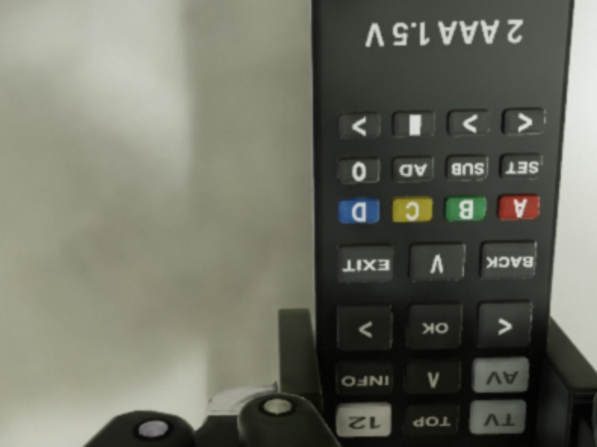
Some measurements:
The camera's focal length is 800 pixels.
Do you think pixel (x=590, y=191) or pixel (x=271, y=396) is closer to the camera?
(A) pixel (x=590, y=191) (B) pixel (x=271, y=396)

(B) pixel (x=271, y=396)

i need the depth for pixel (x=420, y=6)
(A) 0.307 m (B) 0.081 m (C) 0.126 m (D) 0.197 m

(C) 0.126 m

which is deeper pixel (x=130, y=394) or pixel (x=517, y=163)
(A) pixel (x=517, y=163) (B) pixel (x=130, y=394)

(B) pixel (x=130, y=394)

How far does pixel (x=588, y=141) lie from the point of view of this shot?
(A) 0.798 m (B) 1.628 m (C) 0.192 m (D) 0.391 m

(C) 0.192 m

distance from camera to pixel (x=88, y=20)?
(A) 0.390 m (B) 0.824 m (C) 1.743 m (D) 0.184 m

(D) 0.184 m

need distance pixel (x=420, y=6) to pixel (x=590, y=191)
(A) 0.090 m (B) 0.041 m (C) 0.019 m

(A) 0.090 m

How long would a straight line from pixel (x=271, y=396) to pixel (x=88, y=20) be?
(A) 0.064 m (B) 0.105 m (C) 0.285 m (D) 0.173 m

(B) 0.105 m

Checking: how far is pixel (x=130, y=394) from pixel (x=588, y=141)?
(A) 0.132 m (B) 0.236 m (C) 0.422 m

(A) 0.132 m

